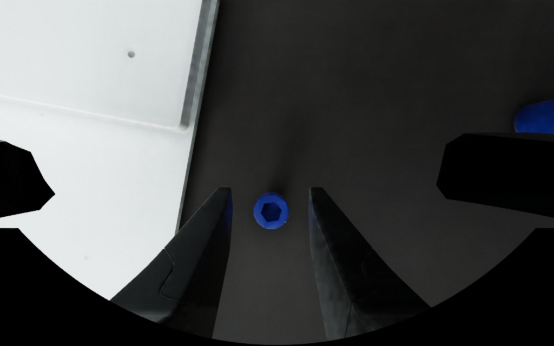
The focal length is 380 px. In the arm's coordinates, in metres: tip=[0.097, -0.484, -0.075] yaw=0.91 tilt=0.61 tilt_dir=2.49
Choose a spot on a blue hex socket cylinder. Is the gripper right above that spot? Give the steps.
Blue hex socket cylinder: pixel (272, 216)
Going straight down, the gripper lands at: (271, 196)
Offset right in the picture ≈ 0.000 m
Offset up in the picture ≈ -0.009 m
Picture right, in the arm's axes = (cos(yaw), sin(yaw)) = (cos(0.91), sin(0.91)) = (0.614, 0.790)
Picture up, in the arm's axes = (-sin(yaw), cos(yaw)) = (-0.790, 0.614)
Move = offset right · picture right + offset up · picture up = 0.000 · (0.614, 0.790) + (-0.009) · (-0.790, 0.614) = (0.007, -0.006) m
Goal = tip + move = (0.097, -0.484) + (0.007, -0.006) = (0.104, -0.490) m
Distance to move = √(0.007² + (-0.006)²) = 0.009 m
Lined up (within 0.02 m)? 0.009 < 0.02, so yes
